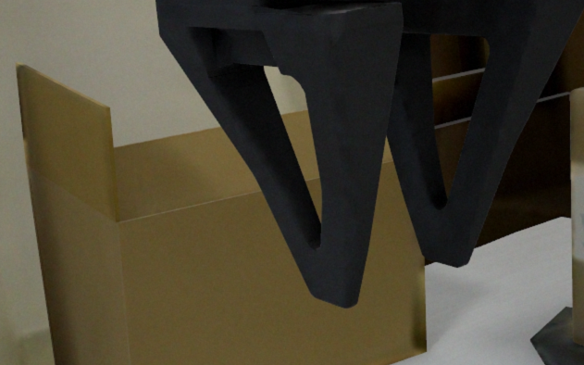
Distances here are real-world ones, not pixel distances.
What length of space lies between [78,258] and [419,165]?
21.9cm

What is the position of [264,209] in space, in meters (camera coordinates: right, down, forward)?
(-0.012, 0.012, 0.470)

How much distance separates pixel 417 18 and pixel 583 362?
0.258m

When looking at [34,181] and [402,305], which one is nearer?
[34,181]

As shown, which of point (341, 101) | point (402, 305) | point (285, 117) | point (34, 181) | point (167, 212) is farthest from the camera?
point (285, 117)

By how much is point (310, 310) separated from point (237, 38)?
9.90 inches

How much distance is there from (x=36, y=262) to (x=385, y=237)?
173 mm

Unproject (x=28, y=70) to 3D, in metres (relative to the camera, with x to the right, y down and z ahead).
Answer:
(-0.111, -0.047, 0.468)

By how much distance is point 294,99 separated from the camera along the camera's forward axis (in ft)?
2.085

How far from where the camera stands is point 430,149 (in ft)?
0.957

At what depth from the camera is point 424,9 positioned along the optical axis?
27.8cm

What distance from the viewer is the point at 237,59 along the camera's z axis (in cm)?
25.8

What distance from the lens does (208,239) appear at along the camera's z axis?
458 millimetres

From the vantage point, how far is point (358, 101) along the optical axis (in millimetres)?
228

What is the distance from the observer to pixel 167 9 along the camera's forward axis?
25.8cm

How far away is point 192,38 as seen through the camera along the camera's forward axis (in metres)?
0.255

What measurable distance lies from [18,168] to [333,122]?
35.0 centimetres

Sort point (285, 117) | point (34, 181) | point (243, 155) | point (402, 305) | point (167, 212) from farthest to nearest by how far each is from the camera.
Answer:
point (285, 117)
point (402, 305)
point (34, 181)
point (167, 212)
point (243, 155)

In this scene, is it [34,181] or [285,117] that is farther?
[285,117]

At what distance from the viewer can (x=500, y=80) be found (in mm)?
262

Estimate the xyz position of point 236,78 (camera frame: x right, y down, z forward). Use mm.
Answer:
(-13, -25, 265)

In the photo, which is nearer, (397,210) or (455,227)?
(455,227)
